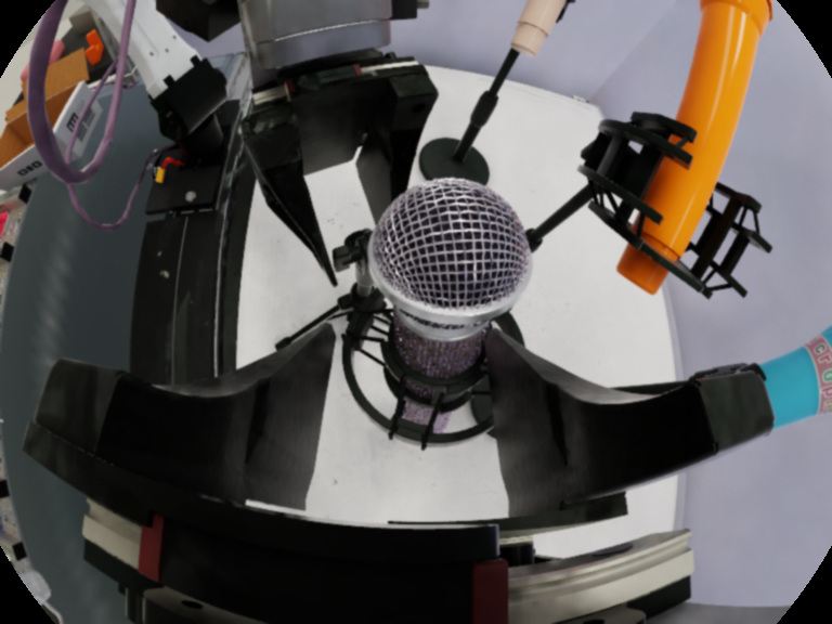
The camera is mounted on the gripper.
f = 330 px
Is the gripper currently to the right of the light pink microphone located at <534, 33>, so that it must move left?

no

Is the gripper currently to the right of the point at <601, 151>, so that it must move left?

no

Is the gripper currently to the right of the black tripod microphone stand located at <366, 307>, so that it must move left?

yes

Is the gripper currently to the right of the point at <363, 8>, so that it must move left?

yes

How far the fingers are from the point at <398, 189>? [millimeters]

approximately 85 millimetres

